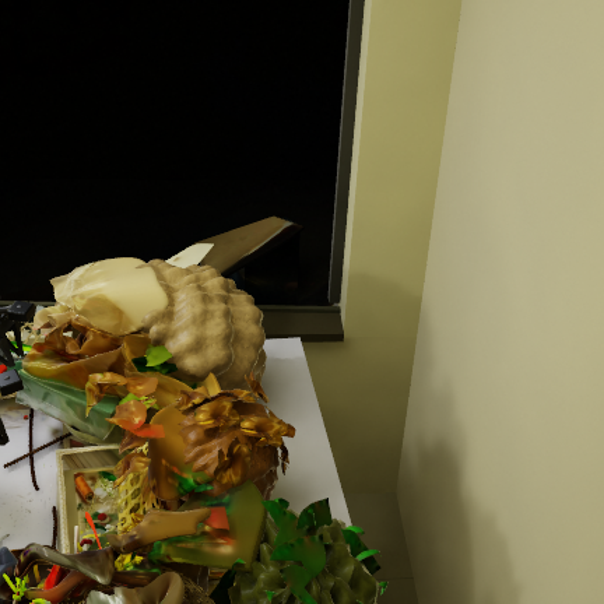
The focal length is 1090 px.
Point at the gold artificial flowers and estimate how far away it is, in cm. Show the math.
Pixel: (221, 438)
Edge pixels: (123, 437), (294, 435)
Size in pixels = sqrt((294 - 123)^2 + (437 - 435)^2) = 171 px
Physical size: about 33.5 cm
Depth = focal length * physical size / size in pixels = 1090 * 33.5 / 171 = 213.5 cm
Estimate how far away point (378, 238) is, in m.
2.724
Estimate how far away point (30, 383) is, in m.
2.293
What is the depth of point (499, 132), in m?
2.088
